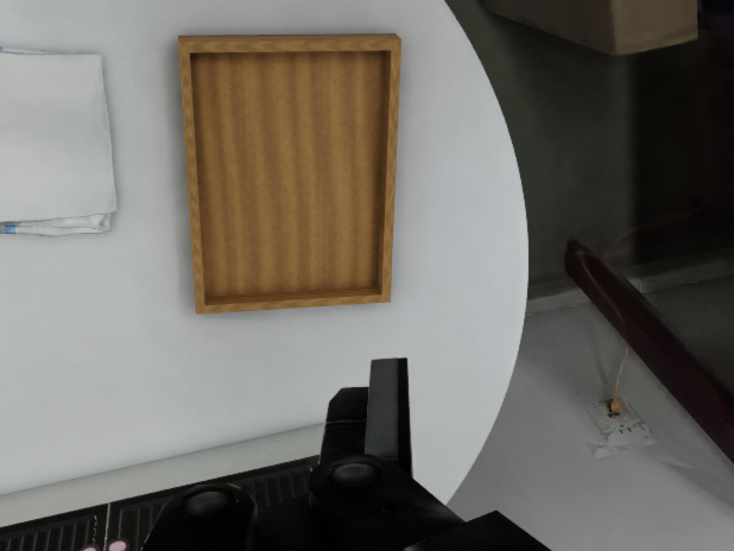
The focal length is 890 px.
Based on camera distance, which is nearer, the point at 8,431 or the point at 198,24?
the point at 198,24

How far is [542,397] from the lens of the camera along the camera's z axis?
4.645 ft

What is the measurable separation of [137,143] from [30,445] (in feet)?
1.014

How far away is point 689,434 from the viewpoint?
1.297 metres

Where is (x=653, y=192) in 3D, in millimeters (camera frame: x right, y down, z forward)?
(542, -156, 1687)

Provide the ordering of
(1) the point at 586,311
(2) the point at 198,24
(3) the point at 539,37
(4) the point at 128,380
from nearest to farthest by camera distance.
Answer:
(2) the point at 198,24
(4) the point at 128,380
(3) the point at 539,37
(1) the point at 586,311

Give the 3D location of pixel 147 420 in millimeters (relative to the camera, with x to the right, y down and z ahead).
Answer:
(-204, 136, 831)

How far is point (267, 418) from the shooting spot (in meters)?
0.854

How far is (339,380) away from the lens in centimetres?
85.0

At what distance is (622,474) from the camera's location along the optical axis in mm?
1238

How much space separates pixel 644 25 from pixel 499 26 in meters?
0.479

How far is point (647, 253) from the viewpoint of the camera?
1744 millimetres

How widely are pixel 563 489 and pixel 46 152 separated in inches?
32.92

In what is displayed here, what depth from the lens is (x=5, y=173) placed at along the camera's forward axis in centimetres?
70.0

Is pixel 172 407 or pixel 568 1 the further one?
pixel 568 1

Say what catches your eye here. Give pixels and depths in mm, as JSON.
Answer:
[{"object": "wooden tray", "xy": [193, 202], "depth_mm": 719}]

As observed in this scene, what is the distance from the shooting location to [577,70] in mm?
1551

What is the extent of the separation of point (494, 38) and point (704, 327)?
612 millimetres
